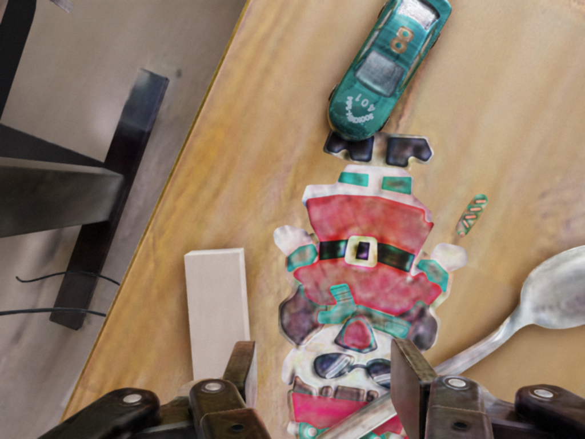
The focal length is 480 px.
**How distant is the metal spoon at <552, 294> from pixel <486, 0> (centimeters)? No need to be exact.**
Around 14 cm.

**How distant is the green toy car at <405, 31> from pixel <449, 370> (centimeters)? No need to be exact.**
Around 15 cm.

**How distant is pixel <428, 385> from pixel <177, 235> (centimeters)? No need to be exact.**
Around 14 cm.

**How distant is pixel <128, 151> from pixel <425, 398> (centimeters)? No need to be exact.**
Around 104 cm.

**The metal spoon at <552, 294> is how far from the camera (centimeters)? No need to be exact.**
It's about 22 cm away.

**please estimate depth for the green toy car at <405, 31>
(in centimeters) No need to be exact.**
Estimated at 20 cm.

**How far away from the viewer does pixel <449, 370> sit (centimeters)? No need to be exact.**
Approximately 21 cm.

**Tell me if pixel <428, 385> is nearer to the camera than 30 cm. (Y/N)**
Y.

